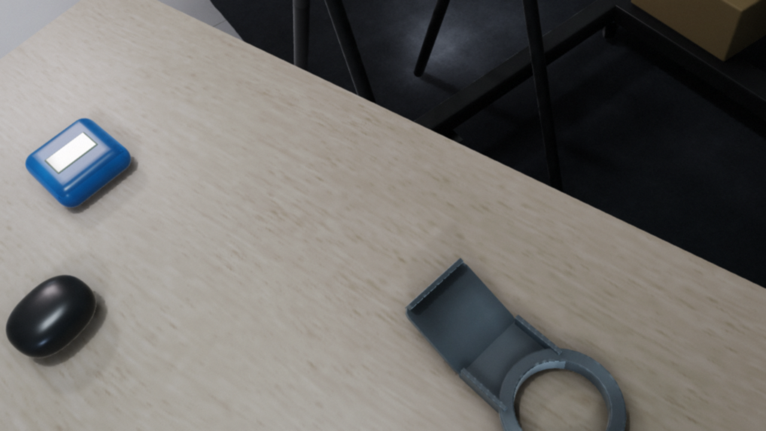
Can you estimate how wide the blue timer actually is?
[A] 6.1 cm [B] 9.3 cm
[A]

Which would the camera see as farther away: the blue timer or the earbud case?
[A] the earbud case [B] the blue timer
[B]

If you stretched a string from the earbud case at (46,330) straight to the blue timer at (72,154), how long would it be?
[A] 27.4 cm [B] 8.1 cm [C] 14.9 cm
[C]

